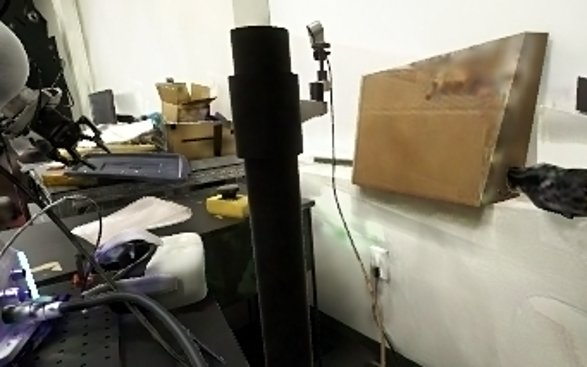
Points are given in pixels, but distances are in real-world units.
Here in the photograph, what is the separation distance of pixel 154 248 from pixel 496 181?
2.912 feet

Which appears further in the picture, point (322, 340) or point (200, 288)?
point (322, 340)

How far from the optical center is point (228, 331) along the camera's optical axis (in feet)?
1.78

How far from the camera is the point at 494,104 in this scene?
0.99 metres

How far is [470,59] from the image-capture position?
1.06 meters

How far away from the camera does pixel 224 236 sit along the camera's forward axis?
106.0cm

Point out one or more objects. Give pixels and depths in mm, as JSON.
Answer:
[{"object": "flat carton", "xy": [484, 104], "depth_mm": 1017}, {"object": "open carton", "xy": [171, 104], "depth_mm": 1807}, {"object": "yellow block", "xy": [226, 199], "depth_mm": 1130}, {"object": "dark blue bin lid", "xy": [147, 166], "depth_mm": 1508}]

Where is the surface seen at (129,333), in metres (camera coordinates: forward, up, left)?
(0.567, -0.214, 0.229)

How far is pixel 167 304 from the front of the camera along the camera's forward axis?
1.954 ft

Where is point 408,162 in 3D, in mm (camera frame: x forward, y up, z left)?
(1192, 68, -380)

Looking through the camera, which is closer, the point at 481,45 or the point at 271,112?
the point at 271,112

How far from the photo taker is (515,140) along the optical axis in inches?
39.53

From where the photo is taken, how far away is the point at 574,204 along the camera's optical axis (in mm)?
859

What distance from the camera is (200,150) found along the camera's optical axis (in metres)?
1.80

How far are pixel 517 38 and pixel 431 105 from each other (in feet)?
0.95

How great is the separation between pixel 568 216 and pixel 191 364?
0.92 metres

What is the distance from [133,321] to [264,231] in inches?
18.67

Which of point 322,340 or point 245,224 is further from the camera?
point 322,340
